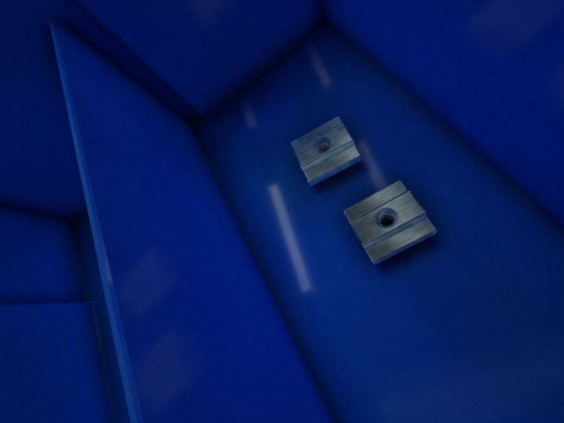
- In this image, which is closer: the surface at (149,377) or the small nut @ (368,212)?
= surface at (149,377)
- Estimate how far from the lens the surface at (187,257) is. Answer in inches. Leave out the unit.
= 2.5
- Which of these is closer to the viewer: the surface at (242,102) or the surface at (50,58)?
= surface at (50,58)
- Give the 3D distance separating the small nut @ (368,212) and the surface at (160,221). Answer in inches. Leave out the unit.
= 2.2
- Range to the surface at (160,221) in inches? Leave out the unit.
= 2.5
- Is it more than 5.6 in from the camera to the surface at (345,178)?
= No.
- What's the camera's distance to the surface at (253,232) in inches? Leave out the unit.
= 4.0
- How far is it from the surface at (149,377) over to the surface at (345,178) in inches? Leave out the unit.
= 3.0
